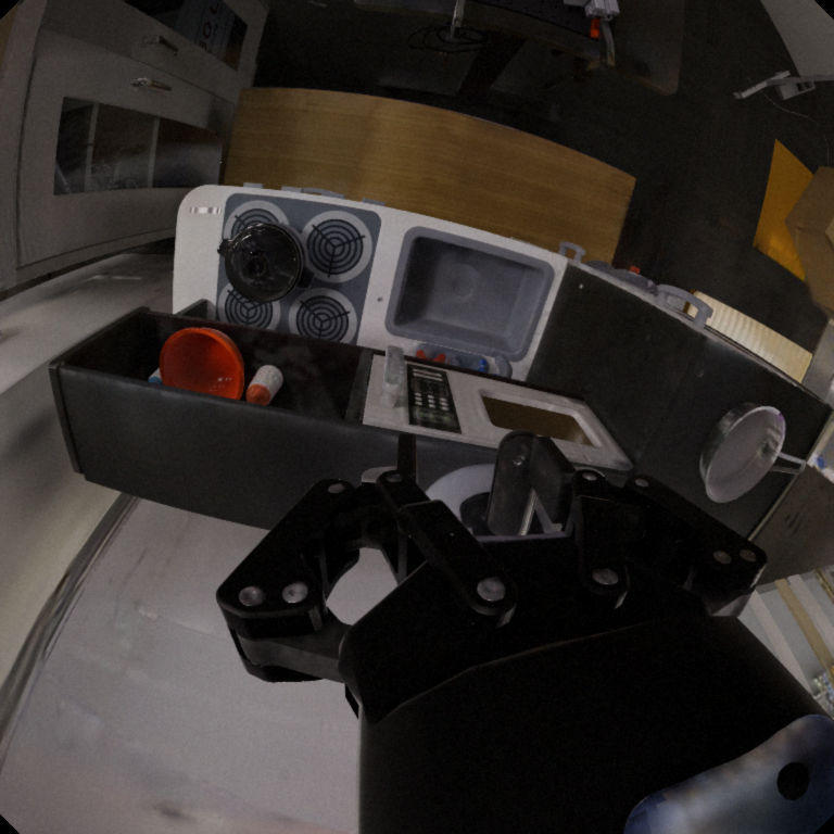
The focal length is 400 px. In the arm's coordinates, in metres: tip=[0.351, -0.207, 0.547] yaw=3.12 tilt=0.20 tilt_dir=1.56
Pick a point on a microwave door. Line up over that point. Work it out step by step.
Microwave door: pixel (416, 402)
Where the gripper would land: (420, 261)
Error right in the picture ≈ -0.016 m
Error up in the picture ≈ -0.075 m
Picture right, in the arm's axes = (cos(yaw), sin(yaw)) = (cos(3.12), sin(3.12)) = (-1.000, 0.022)
Picture up, in the arm's axes = (-sin(yaw), cos(yaw)) = (-0.022, -1.000)
Move = error right * picture right + error up * picture up = -0.016 * (-1.000, 0.022) + (-0.075) * (-0.022, -1.000) = (0.018, 0.075) m
New position = tip + move = (0.351, -0.207) + (0.018, 0.075) = (0.369, -0.132) m
Length of the move = sqrt(0.018^2 + 0.075^2) = 0.077 m
Already lined up (within 0.02 m)? 0.077 >= 0.02, so no
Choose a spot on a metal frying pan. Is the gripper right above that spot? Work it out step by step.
Metal frying pan: pixel (749, 430)
Where the gripper would land: (420, 261)
Error right in the picture ≈ 0.345 m
Error up in the picture ≈ -0.071 m
Picture right, in the arm's axes = (cos(yaw), sin(yaw)) = (cos(3.12), sin(3.12)) = (-1.000, 0.022)
Picture up, in the arm's axes = (-sin(yaw), cos(yaw)) = (-0.022, -1.000)
Move = error right * picture right + error up * picture up = 0.345 * (-1.000, 0.022) + (-0.071) * (-0.022, -1.000) = (-0.343, 0.079) m
New position = tip + move = (0.351, -0.207) + (-0.343, 0.079) = (0.008, -0.128) m
Length of the move = sqrt((-0.343)^2 + 0.079^2) = 0.352 m
Lined up (within 0.02 m)? 0.352 >= 0.02, so no
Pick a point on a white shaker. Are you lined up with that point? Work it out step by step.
White shaker: pixel (258, 393)
Where the gripper would land: (420, 261)
Error right in the picture ≈ -0.186 m
Error up in the picture ≈ -0.088 m
Picture right, in the arm's axes = (cos(yaw), sin(yaw)) = (cos(3.12), sin(3.12)) = (-1.000, 0.022)
Picture up, in the arm's axes = (-sin(yaw), cos(yaw)) = (-0.022, -1.000)
Move = error right * picture right + error up * picture up = -0.186 * (-1.000, 0.022) + (-0.088) * (-0.022, -1.000) = (0.188, 0.084) m
New position = tip + move = (0.351, -0.207) + (0.188, 0.084) = (0.539, -0.123) m
Length of the move = sqrt(0.188^2 + 0.084^2) = 0.206 m
Lined up (within 0.02 m)? 0.206 >= 0.02, so no
